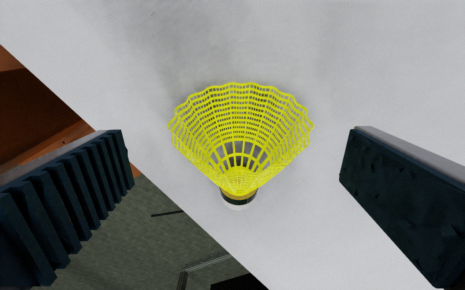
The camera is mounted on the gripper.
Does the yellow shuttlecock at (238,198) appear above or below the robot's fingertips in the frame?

Below.

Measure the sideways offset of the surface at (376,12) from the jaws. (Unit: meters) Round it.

Right: 0.07 m.

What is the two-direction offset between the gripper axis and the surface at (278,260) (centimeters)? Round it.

Right: 5 cm, then down: 16 cm.

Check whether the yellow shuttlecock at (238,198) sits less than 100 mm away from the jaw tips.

Yep.

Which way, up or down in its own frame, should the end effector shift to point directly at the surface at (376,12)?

Up.

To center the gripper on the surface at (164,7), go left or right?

Left.

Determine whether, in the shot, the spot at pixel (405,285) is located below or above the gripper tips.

Below.

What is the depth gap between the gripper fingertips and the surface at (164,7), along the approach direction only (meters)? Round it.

0.05 m.

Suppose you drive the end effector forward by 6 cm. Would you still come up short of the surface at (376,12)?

Nope.

